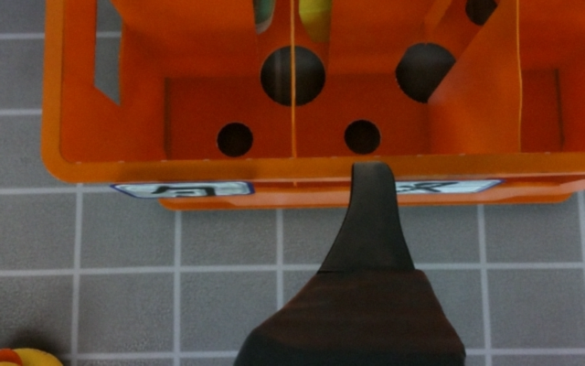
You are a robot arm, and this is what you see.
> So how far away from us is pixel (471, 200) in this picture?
10.8 in
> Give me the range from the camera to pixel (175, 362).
10.8 in
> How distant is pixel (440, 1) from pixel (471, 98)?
2.5 in
